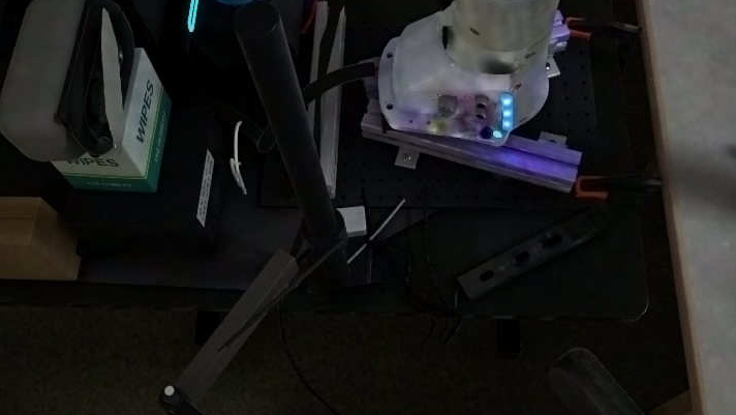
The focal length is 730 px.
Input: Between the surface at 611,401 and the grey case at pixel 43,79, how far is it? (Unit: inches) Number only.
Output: 23.6
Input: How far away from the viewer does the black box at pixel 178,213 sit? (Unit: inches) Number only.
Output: 34.5
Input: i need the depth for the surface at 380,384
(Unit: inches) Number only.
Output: 63.2
